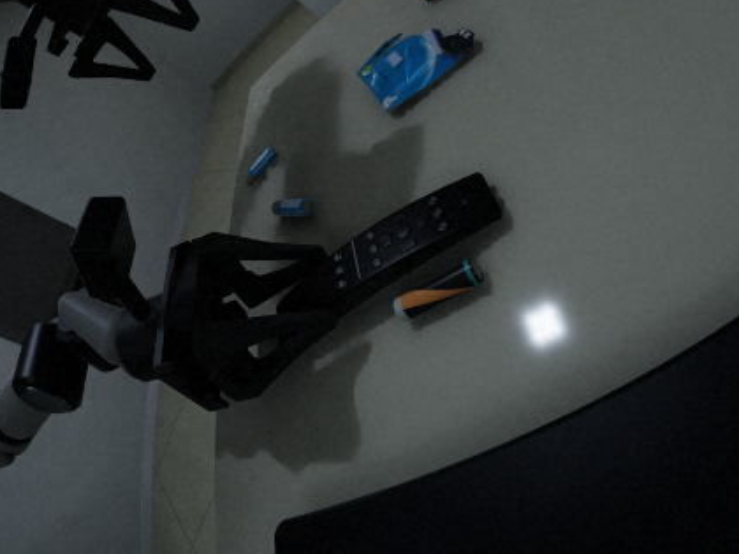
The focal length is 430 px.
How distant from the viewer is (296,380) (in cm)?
28.3

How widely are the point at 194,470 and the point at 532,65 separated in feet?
6.860

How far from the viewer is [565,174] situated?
0.207 meters

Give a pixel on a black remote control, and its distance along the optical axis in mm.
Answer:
(400, 231), 238 mm

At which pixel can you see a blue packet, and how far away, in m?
(410, 62), 0.327 m

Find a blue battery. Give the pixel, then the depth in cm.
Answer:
(278, 210), 37.1 cm

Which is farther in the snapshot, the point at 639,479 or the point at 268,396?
the point at 268,396

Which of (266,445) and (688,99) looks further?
(266,445)

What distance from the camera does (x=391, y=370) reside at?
23.3 centimetres

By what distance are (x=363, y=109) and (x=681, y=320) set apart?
1.025 feet

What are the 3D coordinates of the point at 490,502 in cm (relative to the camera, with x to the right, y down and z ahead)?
(4.4, 8.1, 13.9)

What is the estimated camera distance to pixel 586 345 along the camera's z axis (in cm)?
16.7

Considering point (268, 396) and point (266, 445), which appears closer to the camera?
point (266, 445)

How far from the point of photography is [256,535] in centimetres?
24.7

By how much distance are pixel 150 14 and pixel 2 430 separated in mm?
416

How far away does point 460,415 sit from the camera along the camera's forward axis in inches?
7.63

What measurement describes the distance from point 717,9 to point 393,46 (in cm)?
26.6

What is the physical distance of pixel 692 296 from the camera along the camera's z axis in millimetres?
142

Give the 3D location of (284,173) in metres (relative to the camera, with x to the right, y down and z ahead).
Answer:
(-0.086, -0.105, 0.425)

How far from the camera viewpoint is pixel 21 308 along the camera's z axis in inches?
16.11
